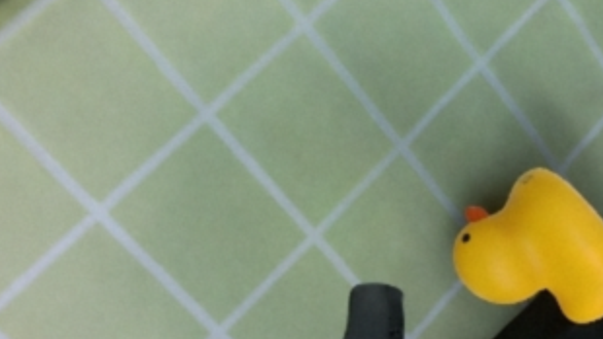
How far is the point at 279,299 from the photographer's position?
8.90 inches

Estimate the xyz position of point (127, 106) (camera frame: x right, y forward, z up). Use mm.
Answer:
(-46, 209, 16)

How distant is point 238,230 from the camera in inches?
8.70

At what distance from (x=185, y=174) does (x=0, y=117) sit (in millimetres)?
48

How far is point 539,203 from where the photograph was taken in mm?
219

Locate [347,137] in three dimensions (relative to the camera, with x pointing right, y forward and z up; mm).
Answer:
(14, 233, 9)

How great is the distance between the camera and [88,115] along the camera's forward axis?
0.206 meters

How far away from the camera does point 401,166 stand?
24.0 cm

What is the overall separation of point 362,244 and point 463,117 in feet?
0.174

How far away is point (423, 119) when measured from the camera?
0.797 ft

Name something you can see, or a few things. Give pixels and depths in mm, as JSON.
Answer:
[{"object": "yellow toy duck", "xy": [528, 263], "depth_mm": 224}]

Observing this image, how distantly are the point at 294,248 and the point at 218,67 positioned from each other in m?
0.056

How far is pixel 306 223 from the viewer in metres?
0.229

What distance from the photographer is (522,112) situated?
0.836 feet

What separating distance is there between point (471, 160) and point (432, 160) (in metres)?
0.015
